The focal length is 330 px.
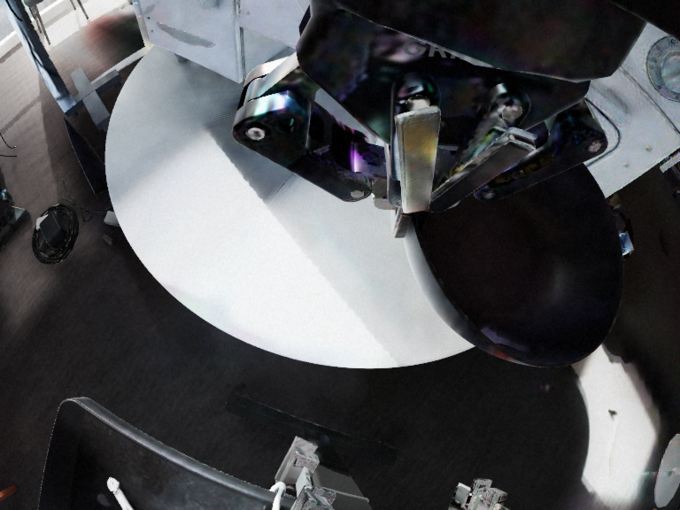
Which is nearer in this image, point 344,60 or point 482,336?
point 344,60

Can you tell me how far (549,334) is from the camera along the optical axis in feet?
0.600

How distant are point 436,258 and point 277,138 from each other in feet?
0.500

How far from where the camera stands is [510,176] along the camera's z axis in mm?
108

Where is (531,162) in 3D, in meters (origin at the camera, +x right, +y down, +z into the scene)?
(0.070, -0.034, 0.101)

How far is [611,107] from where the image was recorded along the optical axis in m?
0.176

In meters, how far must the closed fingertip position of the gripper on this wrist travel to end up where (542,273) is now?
0.136

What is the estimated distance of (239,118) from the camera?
0.084m

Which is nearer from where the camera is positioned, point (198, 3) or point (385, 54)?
point (385, 54)

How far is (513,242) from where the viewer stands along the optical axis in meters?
0.228

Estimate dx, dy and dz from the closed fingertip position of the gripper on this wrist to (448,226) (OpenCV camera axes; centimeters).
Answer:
(4.3, -0.2, 5.0)

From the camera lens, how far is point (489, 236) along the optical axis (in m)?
0.225

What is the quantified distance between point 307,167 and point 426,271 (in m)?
0.074

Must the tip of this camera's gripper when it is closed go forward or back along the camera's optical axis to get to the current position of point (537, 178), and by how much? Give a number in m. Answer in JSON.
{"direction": "back", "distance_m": 0.066}

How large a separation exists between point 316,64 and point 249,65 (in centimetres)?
46.7

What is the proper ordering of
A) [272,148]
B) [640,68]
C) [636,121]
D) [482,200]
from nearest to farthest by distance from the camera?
[272,148] → [482,200] → [640,68] → [636,121]

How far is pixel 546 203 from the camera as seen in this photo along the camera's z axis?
0.224m

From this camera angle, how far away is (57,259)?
1.003 meters

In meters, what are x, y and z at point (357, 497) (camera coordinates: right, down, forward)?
(0.028, 0.389, 0.422)

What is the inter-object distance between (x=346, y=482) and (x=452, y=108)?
2.005ft

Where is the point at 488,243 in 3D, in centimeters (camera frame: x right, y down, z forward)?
(10.9, -0.8, 22.3)

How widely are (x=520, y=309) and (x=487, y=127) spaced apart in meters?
0.176

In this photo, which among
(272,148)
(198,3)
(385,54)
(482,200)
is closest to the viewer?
(385,54)

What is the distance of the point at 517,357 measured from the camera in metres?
0.131

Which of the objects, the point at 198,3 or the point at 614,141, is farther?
the point at 198,3

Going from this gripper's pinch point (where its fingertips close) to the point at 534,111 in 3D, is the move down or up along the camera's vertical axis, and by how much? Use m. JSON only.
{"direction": "up", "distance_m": 0.023}

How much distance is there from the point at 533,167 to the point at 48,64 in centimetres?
185.5
